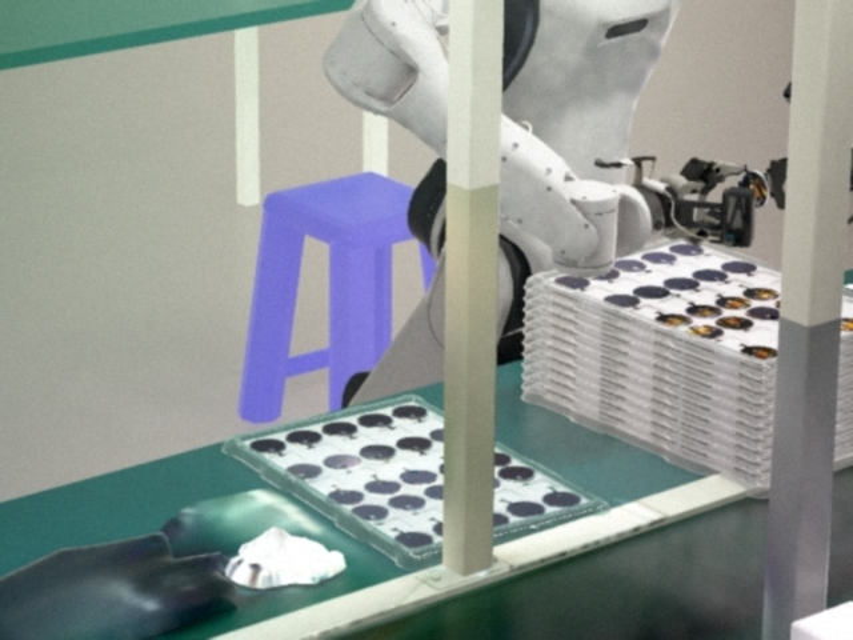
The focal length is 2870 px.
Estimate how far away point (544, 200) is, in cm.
329.0
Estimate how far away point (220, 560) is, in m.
3.136
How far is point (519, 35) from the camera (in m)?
3.636
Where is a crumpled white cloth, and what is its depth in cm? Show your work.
Position in the image: (301, 556)
Edges: (229, 562), (335, 551)
Size in pixels = sqrt((335 - 229)**2 + (562 - 551)**2) = 107 px
True size ~ 11.6 cm
Depth = focal length * true size / size in pixels = 2870 * 11.6 / 107 = 311.1 cm
